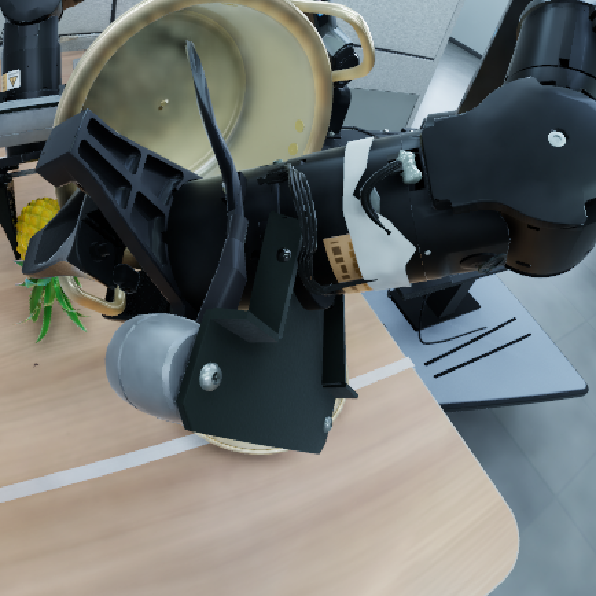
Query: The surface at [3, 350] or the surface at [387, 338], farther from camera? Reply in plain English.
Result: My answer is the surface at [387, 338].
Query: How far do you reckon the yellow pineapple @ [41, 289] is from the surface at [56, 415]? Use centimeters. A rough figure will do. Reply in plain English.
Result: I get 11 centimeters.
Query: Is distance camera to the surface at [56, 415] smaller than 50 centimeters? Yes or no?
Result: Yes.
Query: depth check: the yellow pineapple @ [41, 289] vs the surface at [253, 344], which is farther
Reply in plain English.
Result: The yellow pineapple @ [41, 289] is the farther one.
